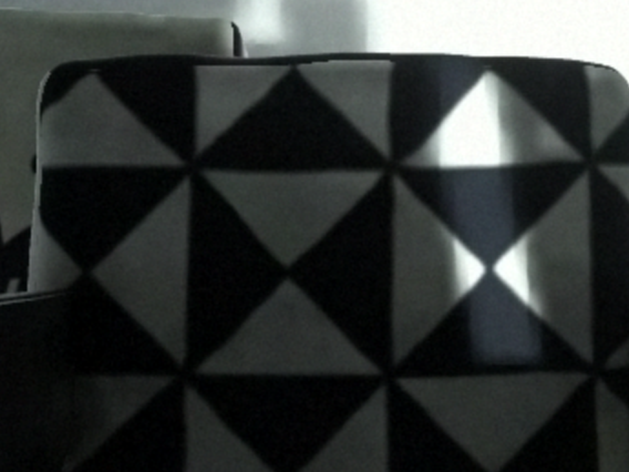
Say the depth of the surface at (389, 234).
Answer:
12.2 centimeters
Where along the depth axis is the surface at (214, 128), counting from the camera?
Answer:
12.3 centimeters
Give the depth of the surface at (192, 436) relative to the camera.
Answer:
12.1 centimeters
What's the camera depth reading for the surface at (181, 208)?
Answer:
12.3 centimeters
